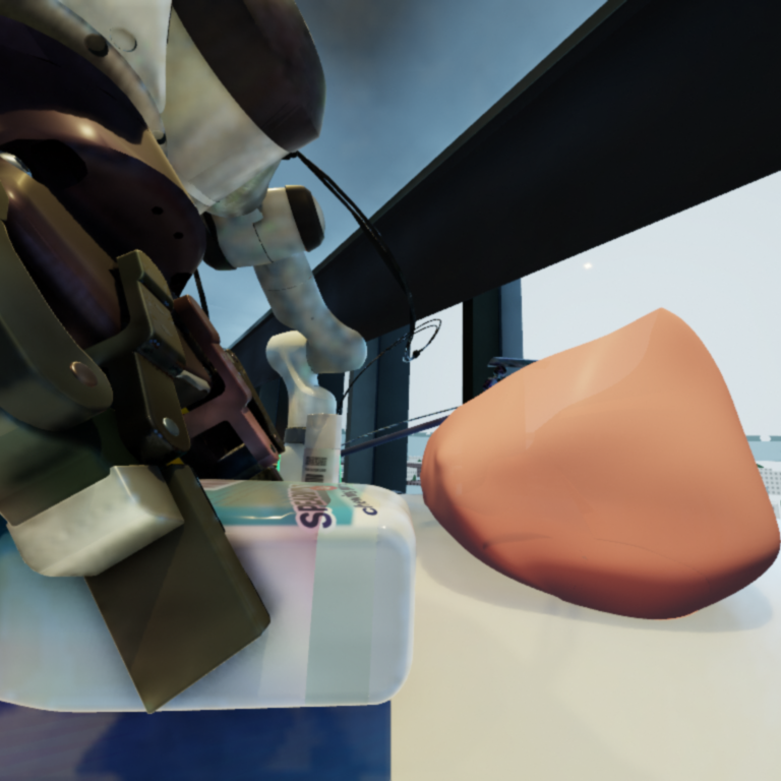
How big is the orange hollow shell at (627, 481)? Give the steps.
Actual size ≈ 16.1 cm
Edges: (467, 551), (744, 431)
Apparent size = sqrt((744 - 467)^2 + (551 - 431)^2) = 302 px
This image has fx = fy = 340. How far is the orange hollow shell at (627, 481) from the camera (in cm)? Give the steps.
Depth = focal length * actual size / apparent size = 340 * 16.1 / 302 = 18.1 cm
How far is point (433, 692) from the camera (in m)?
0.109
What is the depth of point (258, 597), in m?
0.068
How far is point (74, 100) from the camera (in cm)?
9.1
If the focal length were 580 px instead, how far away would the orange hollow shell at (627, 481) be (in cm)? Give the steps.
Depth = focal length * actual size / apparent size = 580 * 16.1 / 302 = 30.9 cm
